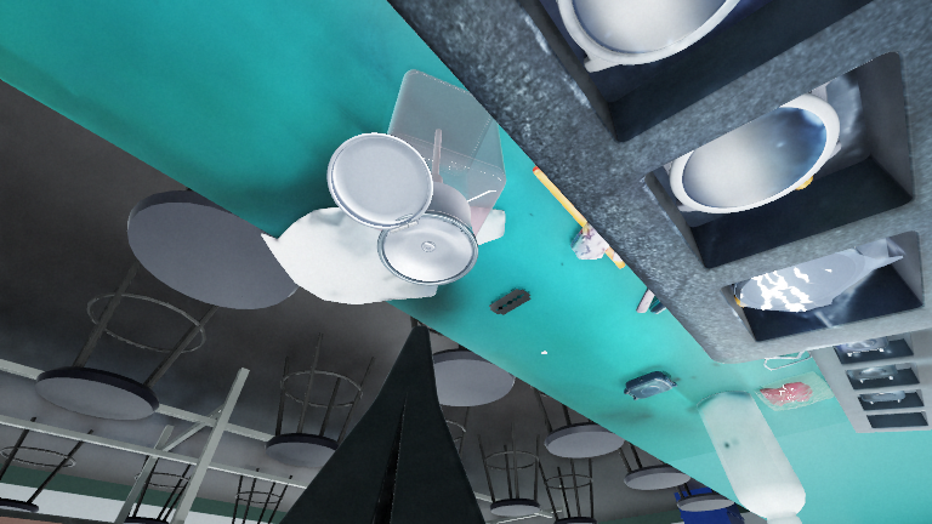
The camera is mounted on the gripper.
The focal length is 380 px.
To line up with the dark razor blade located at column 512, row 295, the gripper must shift right.
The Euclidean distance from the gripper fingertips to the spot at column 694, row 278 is 12.7 centimetres.
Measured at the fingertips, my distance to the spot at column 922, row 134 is 16.1 centimetres.
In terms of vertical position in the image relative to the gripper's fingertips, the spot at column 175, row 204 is further up.
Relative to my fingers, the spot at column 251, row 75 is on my left.
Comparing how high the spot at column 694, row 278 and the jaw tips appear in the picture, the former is higher.
